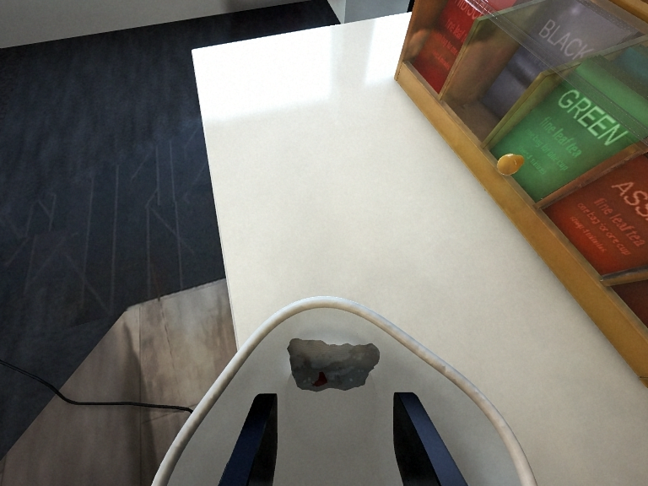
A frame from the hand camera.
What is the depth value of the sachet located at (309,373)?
104 millimetres

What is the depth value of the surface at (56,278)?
1056 millimetres

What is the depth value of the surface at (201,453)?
63 millimetres

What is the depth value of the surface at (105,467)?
801 millimetres

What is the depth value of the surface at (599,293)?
162 millimetres

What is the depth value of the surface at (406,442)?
63 millimetres

